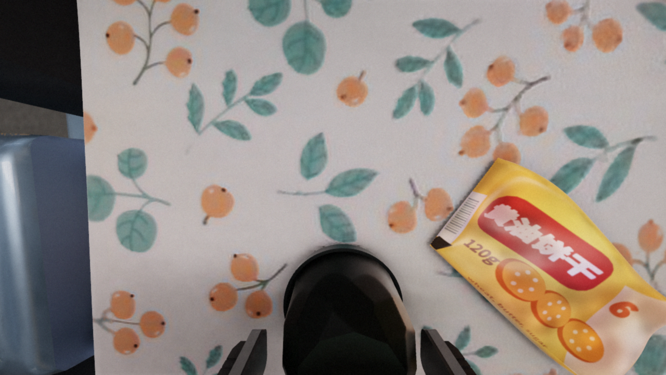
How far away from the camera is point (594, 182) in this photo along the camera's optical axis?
0.15 metres

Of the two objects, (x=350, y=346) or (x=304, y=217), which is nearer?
(x=350, y=346)

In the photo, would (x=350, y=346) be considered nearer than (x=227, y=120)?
Yes

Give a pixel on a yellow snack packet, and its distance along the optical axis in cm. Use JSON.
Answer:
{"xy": [504, 215], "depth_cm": 14.1}

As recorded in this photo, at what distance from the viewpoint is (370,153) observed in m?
0.15

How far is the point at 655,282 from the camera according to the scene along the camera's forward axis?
0.524ft

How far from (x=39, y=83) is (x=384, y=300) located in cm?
41.6

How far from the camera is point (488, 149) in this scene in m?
0.15

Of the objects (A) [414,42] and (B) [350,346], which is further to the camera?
(A) [414,42]

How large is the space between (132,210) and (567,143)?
1.074ft

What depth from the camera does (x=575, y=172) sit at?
155mm

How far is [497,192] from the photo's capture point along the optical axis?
5.55 inches

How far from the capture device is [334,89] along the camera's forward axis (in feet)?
0.50

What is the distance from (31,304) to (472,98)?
0.46 meters

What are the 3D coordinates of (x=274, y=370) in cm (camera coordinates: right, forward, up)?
(-4.7, 16.5, -14.5)

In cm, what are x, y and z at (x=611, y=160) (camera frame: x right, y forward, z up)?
(20.7, 15.4, 2.0)

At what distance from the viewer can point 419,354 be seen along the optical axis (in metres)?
0.16

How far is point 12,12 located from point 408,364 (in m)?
0.42
